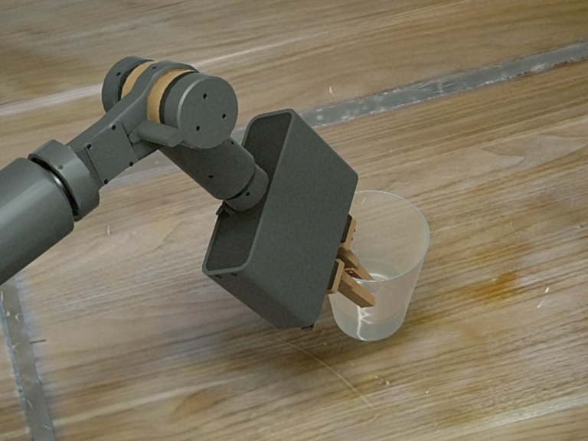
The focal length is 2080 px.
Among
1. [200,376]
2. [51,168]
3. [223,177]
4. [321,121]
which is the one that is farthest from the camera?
[321,121]

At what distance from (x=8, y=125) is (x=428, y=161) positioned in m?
0.382

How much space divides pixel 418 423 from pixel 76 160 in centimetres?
44.6

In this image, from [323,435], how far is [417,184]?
274 mm

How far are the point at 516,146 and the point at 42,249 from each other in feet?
2.043

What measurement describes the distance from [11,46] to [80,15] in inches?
2.89

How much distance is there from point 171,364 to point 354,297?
0.187 metres

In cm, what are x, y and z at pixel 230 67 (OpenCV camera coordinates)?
(-5.9, -14.2, 192.7)

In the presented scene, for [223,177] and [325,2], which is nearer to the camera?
[223,177]

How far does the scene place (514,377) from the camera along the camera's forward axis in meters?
1.713

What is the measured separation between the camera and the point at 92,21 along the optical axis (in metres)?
1.965

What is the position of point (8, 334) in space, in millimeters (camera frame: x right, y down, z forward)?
(-240, 96, 1745)

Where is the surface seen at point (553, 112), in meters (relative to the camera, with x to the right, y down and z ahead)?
(0.236, -0.099, 1.889)

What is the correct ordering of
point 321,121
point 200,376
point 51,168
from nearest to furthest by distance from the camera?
point 51,168 → point 200,376 → point 321,121

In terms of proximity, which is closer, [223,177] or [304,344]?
[223,177]

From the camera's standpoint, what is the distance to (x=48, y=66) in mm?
1931

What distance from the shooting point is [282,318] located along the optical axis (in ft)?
5.113

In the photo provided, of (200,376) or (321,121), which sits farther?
(321,121)

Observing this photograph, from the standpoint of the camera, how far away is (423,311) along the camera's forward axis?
175.5 cm

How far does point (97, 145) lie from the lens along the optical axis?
1395mm

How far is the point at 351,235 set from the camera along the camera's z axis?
63.23 inches

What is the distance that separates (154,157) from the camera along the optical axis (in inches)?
73.31

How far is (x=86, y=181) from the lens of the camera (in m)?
1.375
